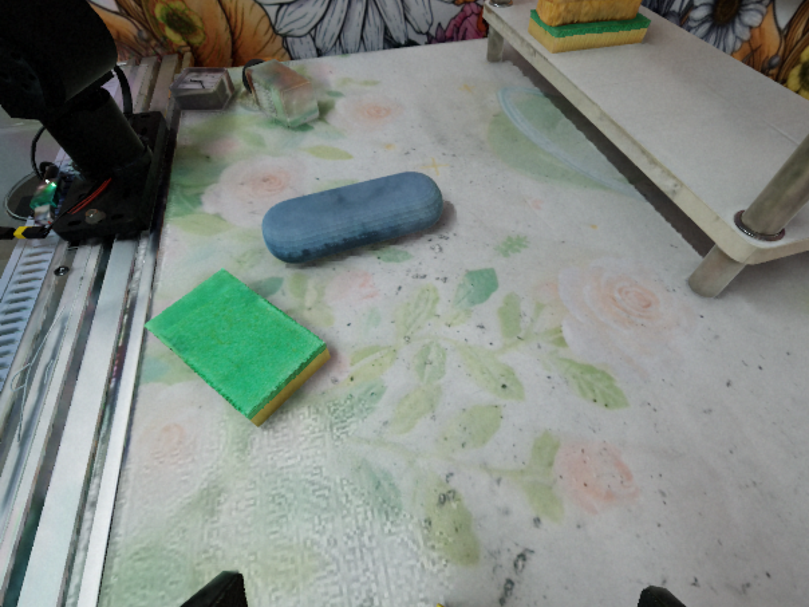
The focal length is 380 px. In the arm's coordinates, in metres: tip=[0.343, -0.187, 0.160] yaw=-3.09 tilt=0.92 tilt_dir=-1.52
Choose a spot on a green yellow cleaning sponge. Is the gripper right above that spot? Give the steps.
Green yellow cleaning sponge: pixel (221, 339)
Spot straight below the gripper: (433, 593)
Gap right in the picture ~ -0.153 m
Gap up in the picture ~ 0.138 m
Picture right, in the arm's axes = (cos(yaw), sin(yaw)) = (cos(-3.09), sin(-3.09)) = (-0.999, -0.052)
Picture up, in the arm's axes = (-sin(yaw), cos(yaw)) = (0.052, -0.999)
Move = gap right * picture right + gap up * picture up = -0.153 * (-0.999, -0.052) + 0.138 * (0.052, -0.999) = (0.160, -0.130) m
Goal = tip + move = (0.343, -0.187) + (0.160, -0.130) = (0.503, -0.317) m
Distance to move = sqrt(0.160**2 + (-0.130)**2) = 0.206 m
Lined up (within 0.02 m)? 0.206 >= 0.02, so no
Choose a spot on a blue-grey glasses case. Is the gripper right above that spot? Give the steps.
Blue-grey glasses case: pixel (378, 209)
Spot straight below the gripper: (433, 593)
Gap right in the picture ~ -0.057 m
Gap up in the picture ~ 0.262 m
Picture right, in the arm's axes = (cos(yaw), sin(yaw)) = (cos(-3.09), sin(-3.09)) = (-0.999, -0.052)
Picture up, in the arm's axes = (-sin(yaw), cos(yaw)) = (0.052, -0.999)
Move = gap right * picture right + gap up * picture up = -0.057 * (-0.999, -0.052) + 0.262 * (0.052, -0.999) = (0.071, -0.259) m
Goal = tip + move = (0.343, -0.187) + (0.071, -0.259) = (0.414, -0.446) m
Distance to move = sqrt(0.071**2 + (-0.259)**2) = 0.269 m
Lined up (within 0.02 m)? 0.269 >= 0.02, so no
